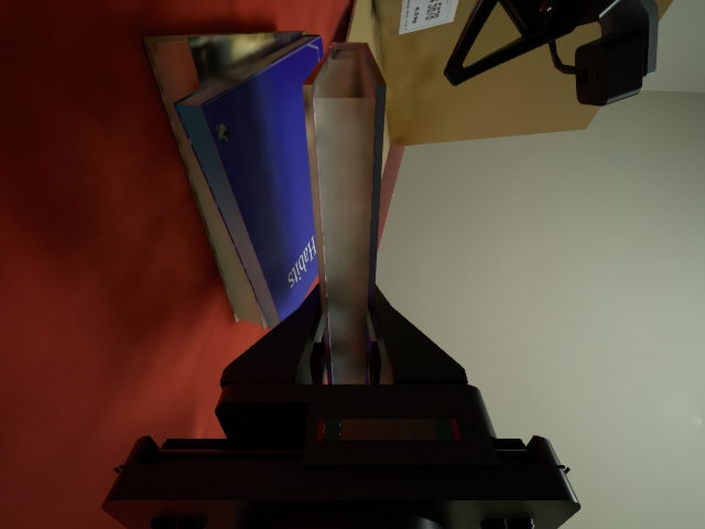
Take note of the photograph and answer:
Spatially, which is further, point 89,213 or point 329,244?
point 89,213

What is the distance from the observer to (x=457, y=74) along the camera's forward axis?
249 mm

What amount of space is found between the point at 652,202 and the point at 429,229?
997mm

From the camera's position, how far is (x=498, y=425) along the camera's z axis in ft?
4.16

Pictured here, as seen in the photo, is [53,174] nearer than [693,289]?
Yes

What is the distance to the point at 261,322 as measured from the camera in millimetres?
302

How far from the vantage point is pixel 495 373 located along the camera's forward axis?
133.2cm

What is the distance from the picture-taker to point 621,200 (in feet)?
4.83

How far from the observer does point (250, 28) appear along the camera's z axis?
26.0 cm

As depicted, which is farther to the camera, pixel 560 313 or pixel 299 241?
pixel 560 313

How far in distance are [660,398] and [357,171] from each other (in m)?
1.69

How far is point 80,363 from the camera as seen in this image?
0.592ft

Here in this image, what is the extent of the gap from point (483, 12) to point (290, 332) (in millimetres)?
265

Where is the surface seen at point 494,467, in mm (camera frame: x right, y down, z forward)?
(31, 44, 69)

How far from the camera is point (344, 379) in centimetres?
16.1

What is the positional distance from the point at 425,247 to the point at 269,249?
4.556ft

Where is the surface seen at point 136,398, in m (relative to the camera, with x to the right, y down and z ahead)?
(-0.151, 0.093, 0.221)
